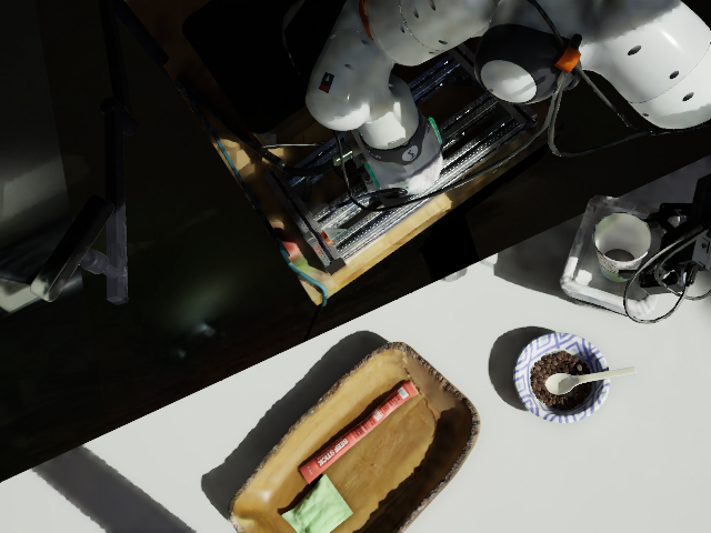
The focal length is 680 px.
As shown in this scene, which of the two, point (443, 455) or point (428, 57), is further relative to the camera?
point (443, 455)

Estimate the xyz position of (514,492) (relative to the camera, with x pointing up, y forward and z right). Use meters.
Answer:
(-0.366, 1.104, 0.258)

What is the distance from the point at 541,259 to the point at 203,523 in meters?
0.779

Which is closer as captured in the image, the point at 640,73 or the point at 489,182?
the point at 640,73

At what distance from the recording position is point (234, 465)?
125.9cm

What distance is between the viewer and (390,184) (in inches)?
51.60

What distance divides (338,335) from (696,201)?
2.157ft

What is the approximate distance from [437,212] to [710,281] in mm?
497

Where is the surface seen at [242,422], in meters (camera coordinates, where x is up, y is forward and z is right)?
(-0.295, 1.288, -0.213)

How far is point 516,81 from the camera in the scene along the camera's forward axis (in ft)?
2.514

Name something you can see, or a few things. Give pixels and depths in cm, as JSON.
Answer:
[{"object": "red packet", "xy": [310, 473], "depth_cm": 118.1}, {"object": "patterned paper bowl", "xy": [537, 348], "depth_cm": 115.5}, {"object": "green packet", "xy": [327, 504], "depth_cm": 114.6}, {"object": "white patterned paper cup", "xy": [613, 242], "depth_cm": 116.9}, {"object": "white spoon", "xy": [552, 383], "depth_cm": 115.0}, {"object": "brown bowl", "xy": [417, 473], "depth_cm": 114.2}]

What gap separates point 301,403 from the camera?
1269 mm

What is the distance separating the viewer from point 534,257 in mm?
1252

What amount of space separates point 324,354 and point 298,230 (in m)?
0.279

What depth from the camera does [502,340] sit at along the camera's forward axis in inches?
47.55

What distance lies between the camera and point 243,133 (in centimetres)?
152.4

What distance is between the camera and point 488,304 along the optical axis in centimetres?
124.1

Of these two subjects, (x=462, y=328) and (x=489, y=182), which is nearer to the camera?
(x=462, y=328)
